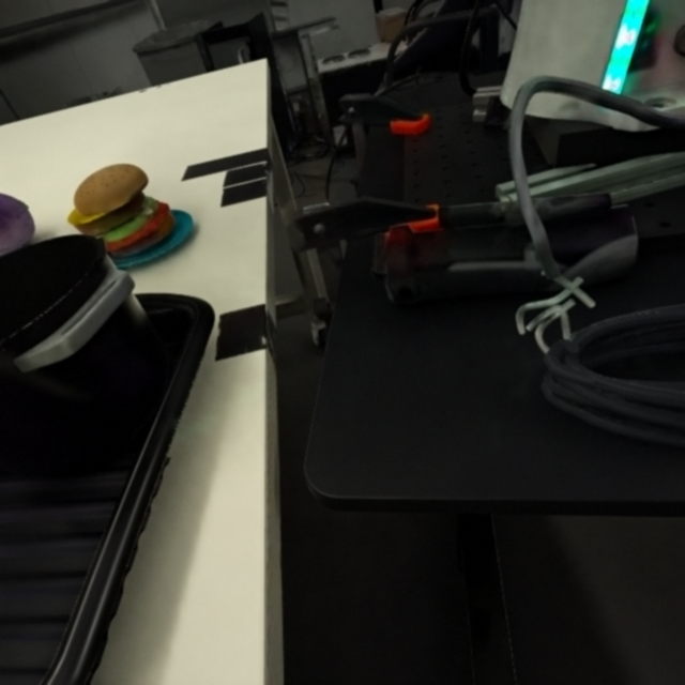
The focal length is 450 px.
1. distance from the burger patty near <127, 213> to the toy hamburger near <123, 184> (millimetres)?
25 mm.
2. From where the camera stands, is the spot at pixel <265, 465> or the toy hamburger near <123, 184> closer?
The spot at pixel <265, 465>.
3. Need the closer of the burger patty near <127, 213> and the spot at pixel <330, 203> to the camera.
The spot at pixel <330, 203>.
